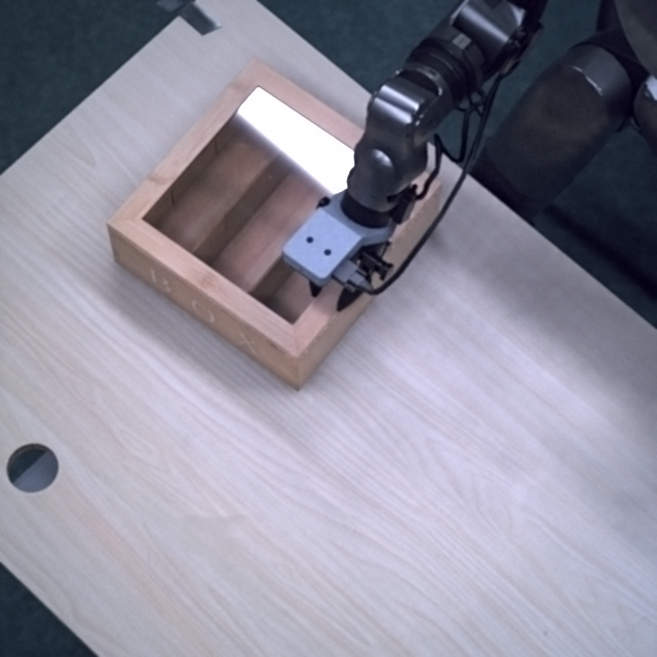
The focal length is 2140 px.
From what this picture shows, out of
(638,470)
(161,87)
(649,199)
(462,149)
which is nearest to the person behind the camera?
(462,149)

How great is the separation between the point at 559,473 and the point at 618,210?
0.865 metres

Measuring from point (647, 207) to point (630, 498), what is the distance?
34.65 inches

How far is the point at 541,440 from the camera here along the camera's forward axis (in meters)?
2.040

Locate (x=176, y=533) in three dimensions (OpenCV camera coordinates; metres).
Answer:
(-0.143, 0.191, 2.005)

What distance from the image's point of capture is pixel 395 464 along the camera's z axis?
2031 millimetres

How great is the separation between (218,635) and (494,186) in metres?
0.572

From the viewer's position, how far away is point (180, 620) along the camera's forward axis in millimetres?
1972

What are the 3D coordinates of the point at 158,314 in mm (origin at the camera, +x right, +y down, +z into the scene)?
(-166, -14, 2091)

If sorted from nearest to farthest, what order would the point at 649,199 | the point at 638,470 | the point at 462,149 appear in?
the point at 462,149, the point at 638,470, the point at 649,199

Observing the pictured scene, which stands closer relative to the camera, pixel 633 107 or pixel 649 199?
pixel 633 107

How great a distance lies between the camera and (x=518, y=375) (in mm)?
2066

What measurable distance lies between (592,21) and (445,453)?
3.546 ft

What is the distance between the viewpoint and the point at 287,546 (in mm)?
2000

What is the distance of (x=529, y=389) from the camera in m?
2.061

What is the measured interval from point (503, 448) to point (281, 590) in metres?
0.252

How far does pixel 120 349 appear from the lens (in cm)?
207.7

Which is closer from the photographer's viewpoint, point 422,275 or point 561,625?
point 561,625

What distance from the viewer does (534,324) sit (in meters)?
2.087

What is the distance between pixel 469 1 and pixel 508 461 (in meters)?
0.439

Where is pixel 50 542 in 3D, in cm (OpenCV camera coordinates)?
(-25.9, 20.0, 200.1)

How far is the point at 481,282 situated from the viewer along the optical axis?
6.903 ft

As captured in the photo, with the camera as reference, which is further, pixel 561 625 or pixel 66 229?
pixel 66 229
